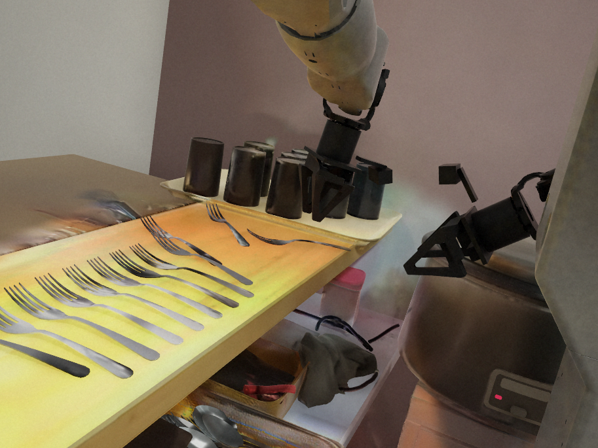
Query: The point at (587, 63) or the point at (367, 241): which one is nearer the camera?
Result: The point at (587, 63).
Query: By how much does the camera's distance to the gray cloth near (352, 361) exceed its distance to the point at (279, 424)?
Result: 28cm.
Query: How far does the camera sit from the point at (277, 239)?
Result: 97cm.
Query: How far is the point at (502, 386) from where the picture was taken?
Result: 87cm.
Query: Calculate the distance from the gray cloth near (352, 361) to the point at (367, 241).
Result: 23cm.
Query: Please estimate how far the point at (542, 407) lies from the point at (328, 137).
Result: 50cm.
